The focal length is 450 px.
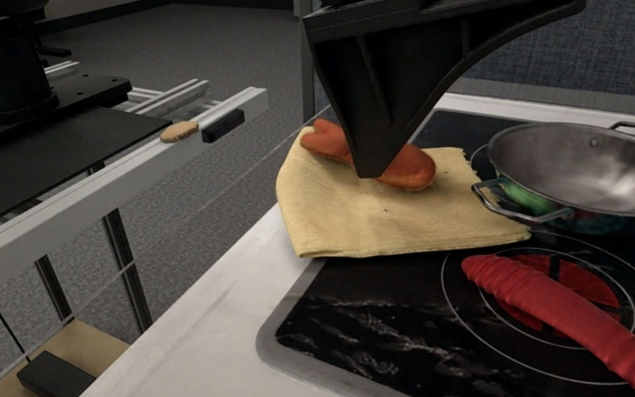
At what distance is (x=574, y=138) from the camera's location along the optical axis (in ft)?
0.914

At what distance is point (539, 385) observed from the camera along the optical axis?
6.33 inches

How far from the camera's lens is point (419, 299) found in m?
0.197

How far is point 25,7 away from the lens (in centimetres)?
32.5

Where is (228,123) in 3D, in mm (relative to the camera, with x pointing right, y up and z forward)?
(-74, 62, 378)

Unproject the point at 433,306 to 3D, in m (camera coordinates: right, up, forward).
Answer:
(0.049, -0.045, 0.193)

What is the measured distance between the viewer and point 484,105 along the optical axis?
39.5 centimetres

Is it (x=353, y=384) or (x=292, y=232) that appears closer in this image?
(x=353, y=384)

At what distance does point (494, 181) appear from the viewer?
227mm

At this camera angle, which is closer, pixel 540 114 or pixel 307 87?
pixel 540 114

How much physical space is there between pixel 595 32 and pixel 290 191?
0.357 m

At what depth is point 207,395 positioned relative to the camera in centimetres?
16.3

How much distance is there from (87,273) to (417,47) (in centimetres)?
121.4

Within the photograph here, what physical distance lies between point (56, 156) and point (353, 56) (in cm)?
23.4

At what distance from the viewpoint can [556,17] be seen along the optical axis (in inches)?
5.89

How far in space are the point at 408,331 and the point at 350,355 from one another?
26 millimetres

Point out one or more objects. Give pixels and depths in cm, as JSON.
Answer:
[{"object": "metal pot", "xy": [558, 183], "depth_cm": 27.3}]

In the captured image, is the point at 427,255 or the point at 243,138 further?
the point at 243,138
